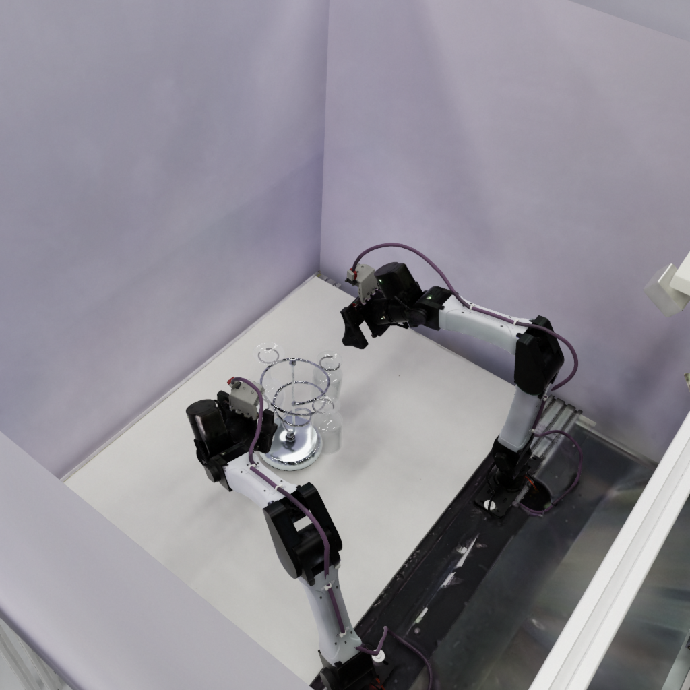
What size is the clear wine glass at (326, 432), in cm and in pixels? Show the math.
Real span ≈ 12.8 cm
Opposite edges: (326, 395), (326, 454)
Span in the image = 454 - 395 = 59 px
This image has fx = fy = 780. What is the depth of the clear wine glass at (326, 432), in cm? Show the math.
Distance from the camera = focal length · real span / span in the image = 780 · 12.8 / 59 = 169.2 cm
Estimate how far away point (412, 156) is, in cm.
182.1
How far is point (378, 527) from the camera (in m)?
1.709
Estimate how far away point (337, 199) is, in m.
2.067
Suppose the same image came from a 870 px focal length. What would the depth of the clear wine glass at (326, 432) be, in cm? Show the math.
Distance from the camera = focal length · real span / span in the image = 870 · 12.8 / 59 = 188.7 cm
